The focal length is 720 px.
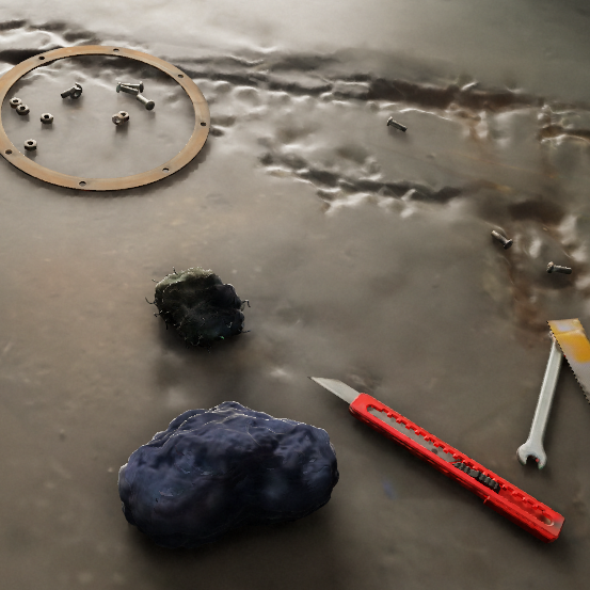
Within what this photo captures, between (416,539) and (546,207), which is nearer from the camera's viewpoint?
(416,539)

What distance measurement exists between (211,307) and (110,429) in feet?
0.251

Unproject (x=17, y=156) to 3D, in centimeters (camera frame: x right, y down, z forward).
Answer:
(-16.5, -8.2, 42.6)

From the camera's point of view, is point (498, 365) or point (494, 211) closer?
point (498, 365)

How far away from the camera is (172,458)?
29.2 centimetres

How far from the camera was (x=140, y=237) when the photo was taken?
407mm

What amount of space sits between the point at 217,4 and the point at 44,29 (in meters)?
0.132

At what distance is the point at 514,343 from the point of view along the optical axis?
0.403 meters

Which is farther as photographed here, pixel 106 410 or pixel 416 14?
pixel 416 14

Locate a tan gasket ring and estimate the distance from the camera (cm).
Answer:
(24, 164), 42.3 cm

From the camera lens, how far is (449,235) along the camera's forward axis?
446mm

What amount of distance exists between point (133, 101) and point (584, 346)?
320 millimetres

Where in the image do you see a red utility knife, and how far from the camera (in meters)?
(434, 448), 0.344 meters

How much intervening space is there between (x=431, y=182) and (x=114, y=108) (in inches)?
8.41

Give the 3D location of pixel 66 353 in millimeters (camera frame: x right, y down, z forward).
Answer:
(-112, 29, 352)

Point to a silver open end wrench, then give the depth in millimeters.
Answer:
(553, 365), 391 millimeters

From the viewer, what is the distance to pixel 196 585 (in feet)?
0.964

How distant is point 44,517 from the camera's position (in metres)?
0.302

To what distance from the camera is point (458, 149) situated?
0.502 meters

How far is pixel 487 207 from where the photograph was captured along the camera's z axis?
472 millimetres
